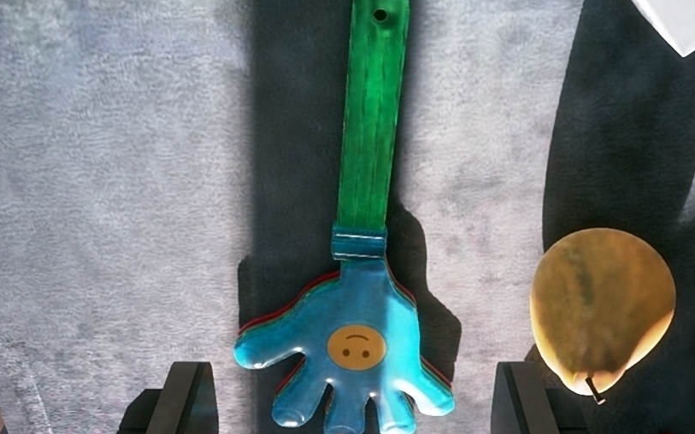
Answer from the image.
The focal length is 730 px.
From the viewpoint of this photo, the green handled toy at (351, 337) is 40.0 cm away.
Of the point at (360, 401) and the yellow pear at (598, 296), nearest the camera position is the yellow pear at (598, 296).
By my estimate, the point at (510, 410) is 13.1 cm from the camera.
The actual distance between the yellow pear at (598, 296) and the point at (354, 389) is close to 15.5 cm.
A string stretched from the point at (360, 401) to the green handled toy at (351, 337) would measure 4.9 cm.
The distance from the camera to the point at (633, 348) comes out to 32.8 cm.
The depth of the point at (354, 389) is 42.0 cm.
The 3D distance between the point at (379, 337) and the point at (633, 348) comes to 13.4 cm.
